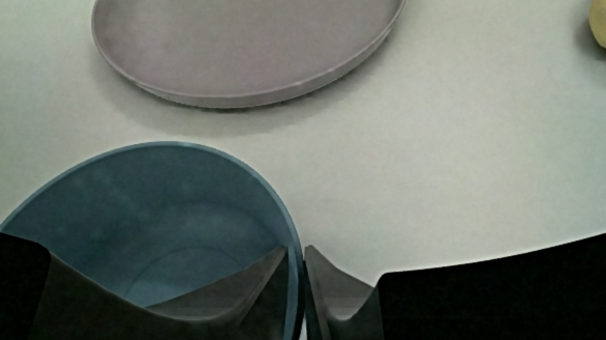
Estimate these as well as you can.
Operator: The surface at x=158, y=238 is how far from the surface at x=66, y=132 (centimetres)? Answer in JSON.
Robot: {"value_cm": 15.1}
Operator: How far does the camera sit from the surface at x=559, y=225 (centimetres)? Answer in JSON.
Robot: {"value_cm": 19.3}
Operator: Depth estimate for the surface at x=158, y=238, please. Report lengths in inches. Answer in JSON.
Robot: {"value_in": 6.9}
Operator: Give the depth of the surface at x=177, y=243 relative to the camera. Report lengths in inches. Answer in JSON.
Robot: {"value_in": 6.8}
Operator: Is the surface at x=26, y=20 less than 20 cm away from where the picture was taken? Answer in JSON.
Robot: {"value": false}
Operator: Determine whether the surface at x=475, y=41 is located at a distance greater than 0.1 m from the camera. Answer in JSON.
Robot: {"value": true}
